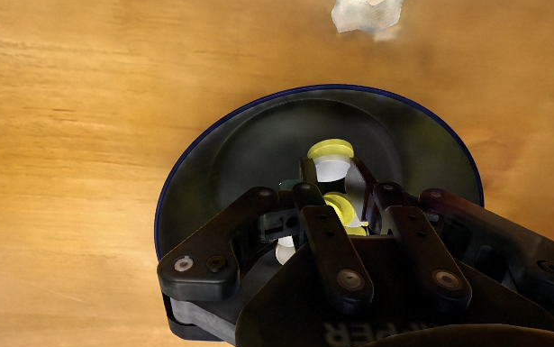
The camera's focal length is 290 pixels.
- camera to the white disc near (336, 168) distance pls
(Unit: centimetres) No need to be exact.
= 17
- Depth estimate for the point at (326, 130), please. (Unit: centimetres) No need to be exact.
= 19
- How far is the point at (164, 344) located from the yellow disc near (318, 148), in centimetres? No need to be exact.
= 26
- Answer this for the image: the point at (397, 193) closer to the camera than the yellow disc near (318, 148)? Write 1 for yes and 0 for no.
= 1
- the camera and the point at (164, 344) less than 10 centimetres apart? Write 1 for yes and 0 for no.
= 0
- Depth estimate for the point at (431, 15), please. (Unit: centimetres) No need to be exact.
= 16
